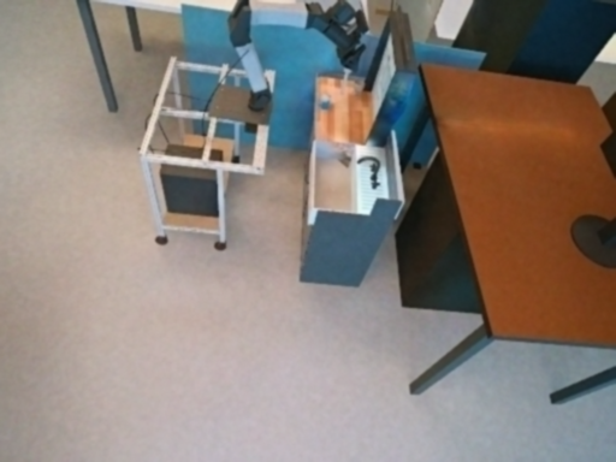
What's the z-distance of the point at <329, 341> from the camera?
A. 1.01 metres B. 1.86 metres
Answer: B.
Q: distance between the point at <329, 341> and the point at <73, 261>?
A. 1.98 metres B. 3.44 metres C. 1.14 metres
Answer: C.
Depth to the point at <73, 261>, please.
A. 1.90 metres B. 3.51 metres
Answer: A.
